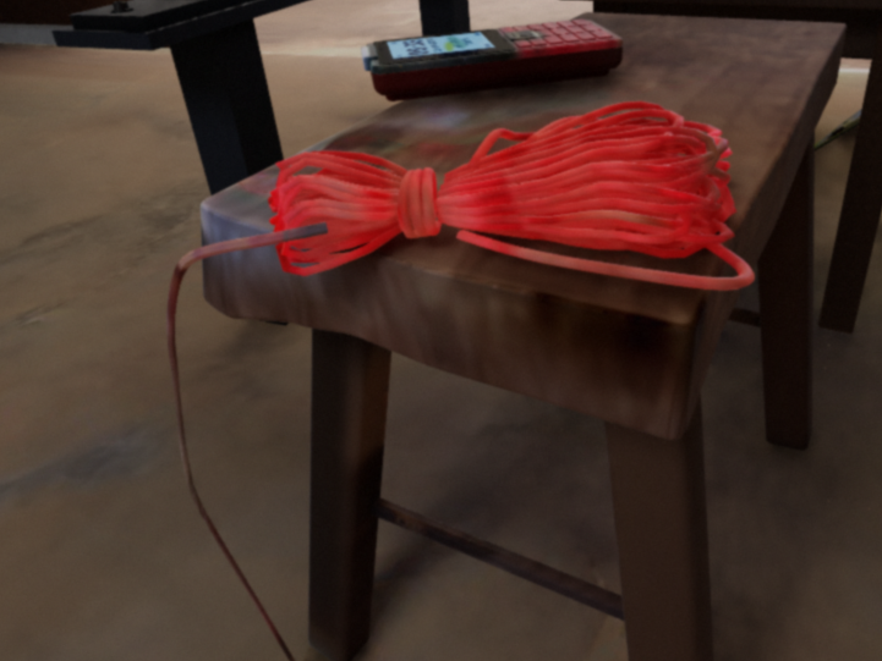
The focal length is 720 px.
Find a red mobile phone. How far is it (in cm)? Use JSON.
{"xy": [483, 64], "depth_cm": 33.4}
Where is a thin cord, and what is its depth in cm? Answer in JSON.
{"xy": [170, 319], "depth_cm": 20.2}
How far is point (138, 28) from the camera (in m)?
0.517
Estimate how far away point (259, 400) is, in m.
0.643
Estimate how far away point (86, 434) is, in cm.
61.9
